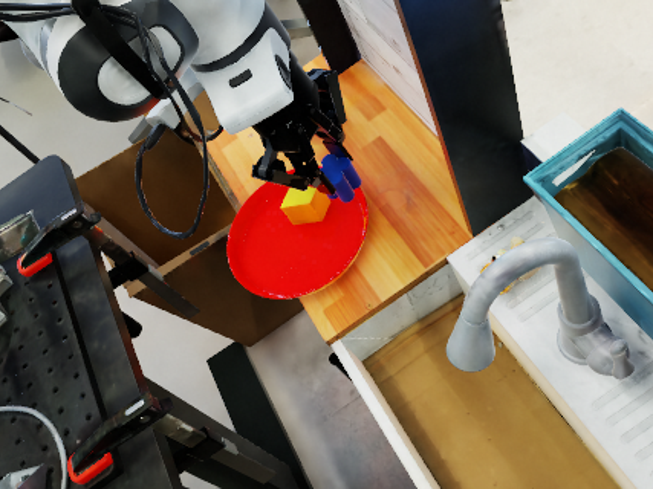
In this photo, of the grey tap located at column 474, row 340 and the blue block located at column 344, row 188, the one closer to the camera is the grey tap.
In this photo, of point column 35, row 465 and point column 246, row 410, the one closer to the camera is point column 35, row 465.
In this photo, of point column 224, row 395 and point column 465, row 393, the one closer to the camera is point column 465, row 393.
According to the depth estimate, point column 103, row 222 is 4.5 feet from the camera.
